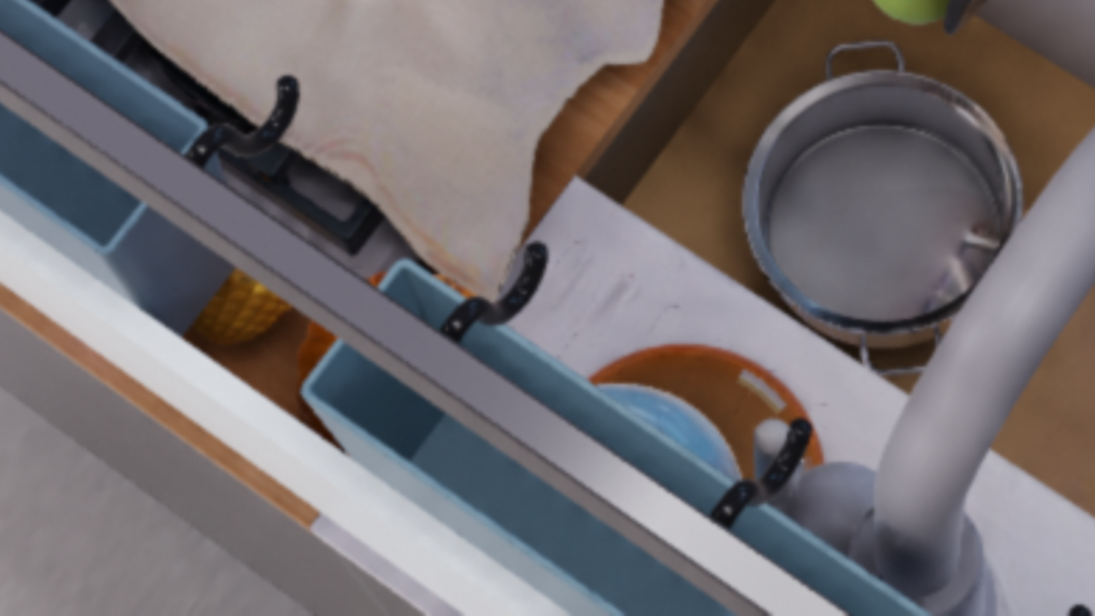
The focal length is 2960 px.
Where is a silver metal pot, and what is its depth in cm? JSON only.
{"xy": [917, 180], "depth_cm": 102.9}
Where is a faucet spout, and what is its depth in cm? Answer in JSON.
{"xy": [973, 385], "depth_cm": 70.0}
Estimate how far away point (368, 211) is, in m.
0.908
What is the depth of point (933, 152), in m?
1.033
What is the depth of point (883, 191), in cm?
102.9
